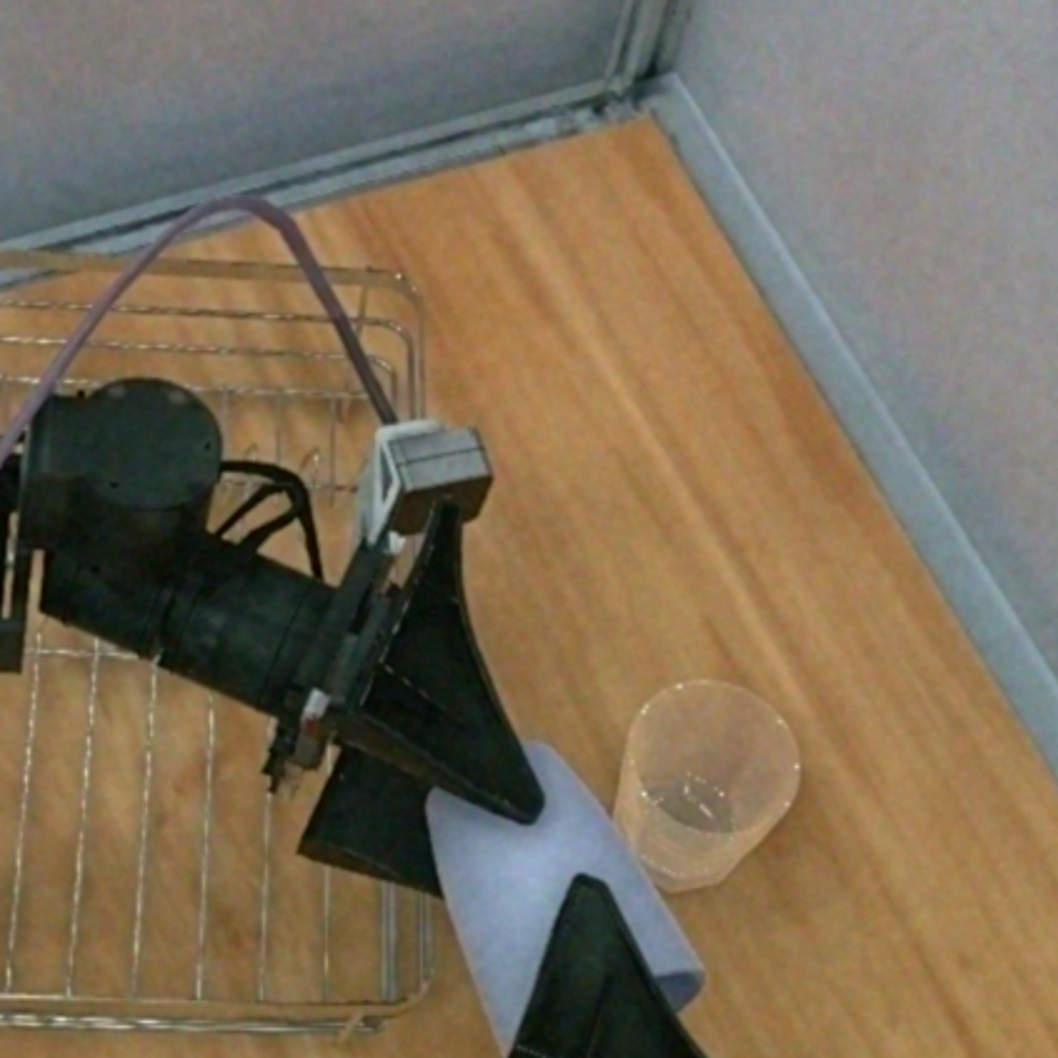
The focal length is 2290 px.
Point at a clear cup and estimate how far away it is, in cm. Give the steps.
Pixel: (689, 781)
Endpoints: (635, 717), (760, 842)
Span in the image = sqrt((760 - 635)^2 + (842 - 717)^2) = 177 px
Actual span: about 8.3 cm
Distance = focal length * actual span / span in the image = 2290 * 8.3 / 177 = 107.4 cm
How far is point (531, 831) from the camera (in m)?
0.822
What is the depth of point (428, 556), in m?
0.853
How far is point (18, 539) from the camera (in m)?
0.838
